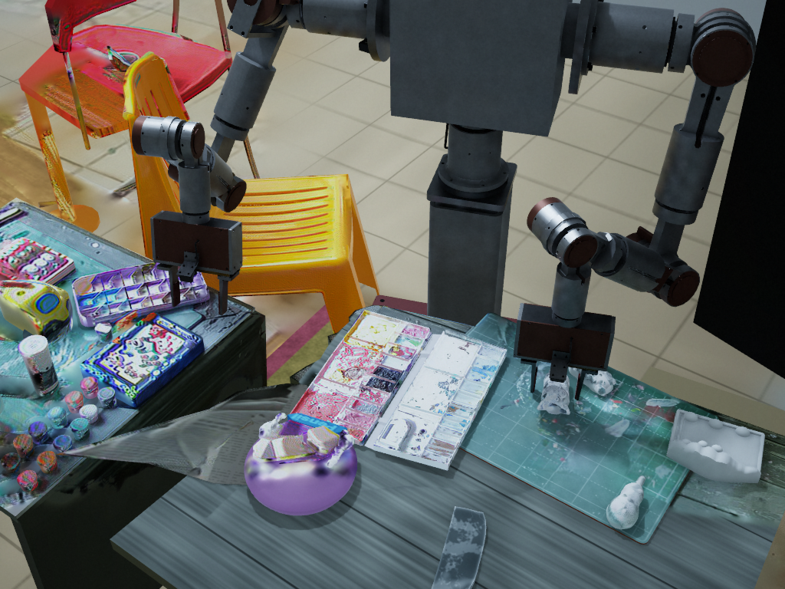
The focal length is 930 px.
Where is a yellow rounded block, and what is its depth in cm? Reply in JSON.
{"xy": [31, 305], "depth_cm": 189.6}
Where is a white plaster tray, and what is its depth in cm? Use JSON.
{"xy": [694, 434], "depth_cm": 151.2}
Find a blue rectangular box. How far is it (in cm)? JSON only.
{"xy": [141, 373], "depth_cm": 181.0}
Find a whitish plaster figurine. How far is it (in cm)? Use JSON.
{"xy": [557, 399], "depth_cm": 155.1}
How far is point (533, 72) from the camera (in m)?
1.545
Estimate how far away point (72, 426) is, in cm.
171.2
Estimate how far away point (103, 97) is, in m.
2.698
